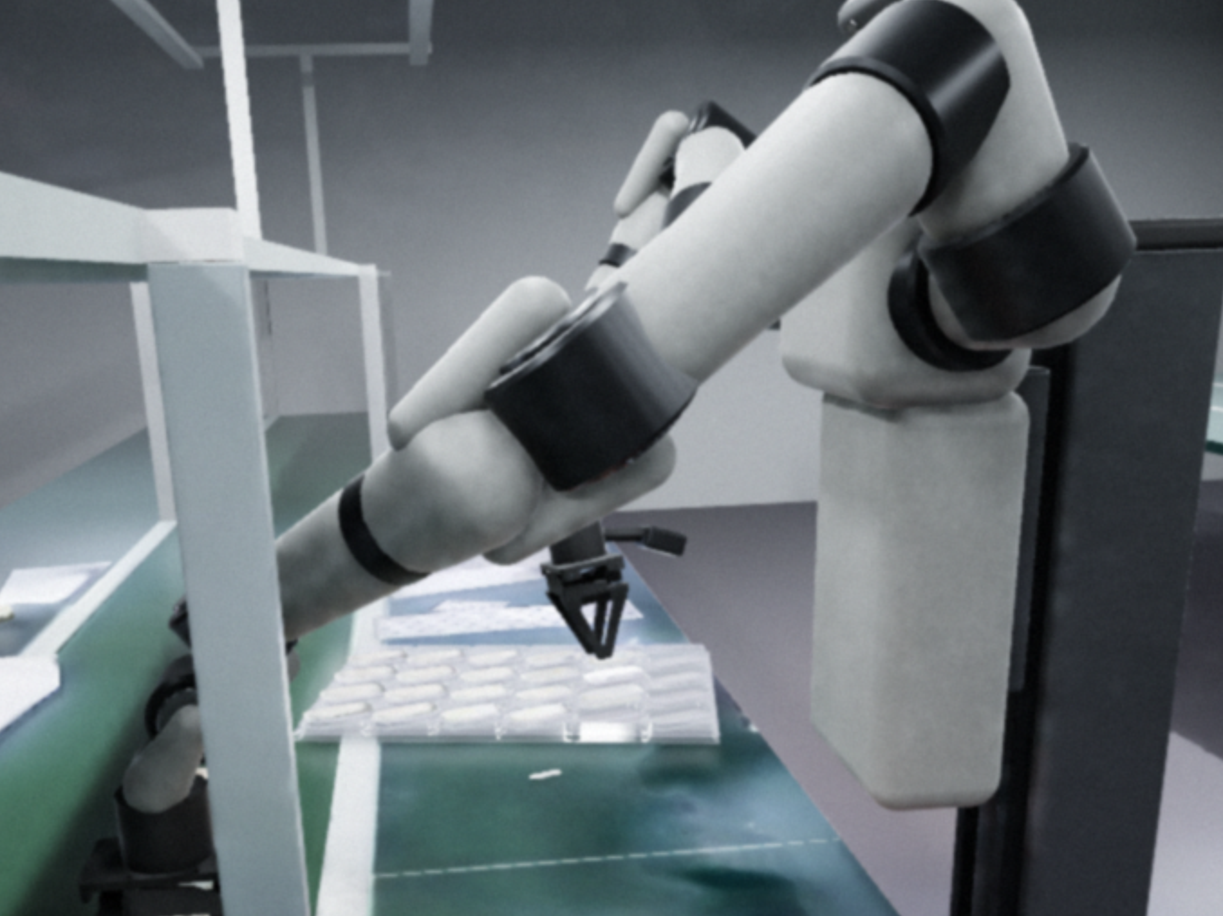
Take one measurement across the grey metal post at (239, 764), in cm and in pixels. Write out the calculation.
True size ≈ 3.7 cm
Edges: (206, 767), (295, 759)
Size in the image = √((295 - 206)² + (767 - 759)²) = 89 px
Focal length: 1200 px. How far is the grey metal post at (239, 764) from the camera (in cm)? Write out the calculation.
Distance = focal length · true size / size in the image = 1200 · 3.7 / 89 = 49.9 cm
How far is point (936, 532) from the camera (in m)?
0.77
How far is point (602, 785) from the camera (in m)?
1.13
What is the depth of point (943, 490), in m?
0.76
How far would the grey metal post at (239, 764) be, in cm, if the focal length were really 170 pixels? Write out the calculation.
Distance = focal length · true size / size in the image = 170 · 3.7 / 89 = 7.1 cm
